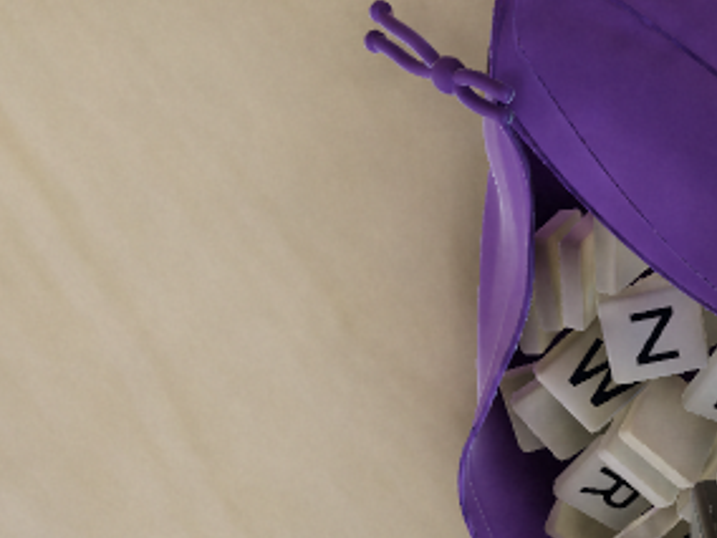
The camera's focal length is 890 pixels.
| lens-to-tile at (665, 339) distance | 16 centimeters |
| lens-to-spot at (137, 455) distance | 23 centimeters |
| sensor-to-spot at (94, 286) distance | 21 centimeters |
